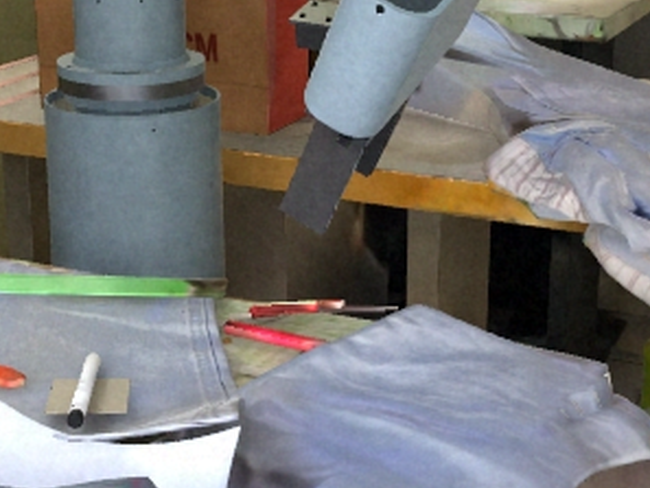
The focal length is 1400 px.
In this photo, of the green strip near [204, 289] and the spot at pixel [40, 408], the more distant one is the green strip near [204, 289].
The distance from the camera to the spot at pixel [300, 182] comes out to 79.9 centimeters.
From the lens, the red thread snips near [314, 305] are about 97.0 centimeters away.
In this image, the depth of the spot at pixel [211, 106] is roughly 126.6 centimeters.
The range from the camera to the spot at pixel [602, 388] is 89.9 centimeters.
